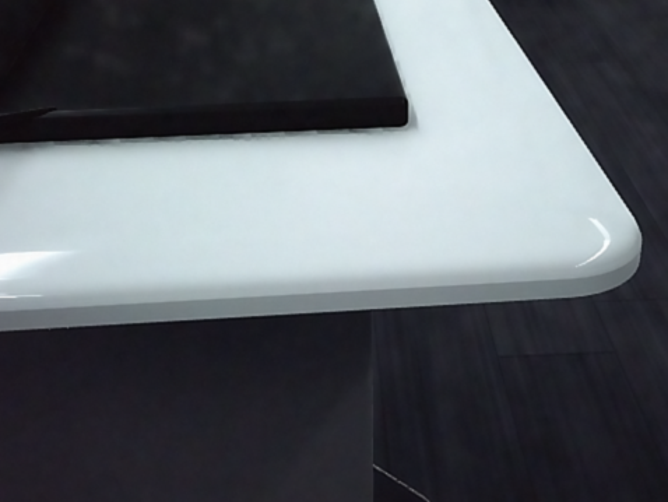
- Determine the distance from the surface at column 489, row 132 to the black rectangular slab @ column 126, row 25. I need it in mm.
= 299
- Can you tell me which is farther away, the surface at column 615, row 399 or the black rectangular slab @ column 126, row 25?
= surface at column 615, row 399
- What depth would a depth sensor at the camera report for the surface at column 41, row 232 (mm)?
= 564
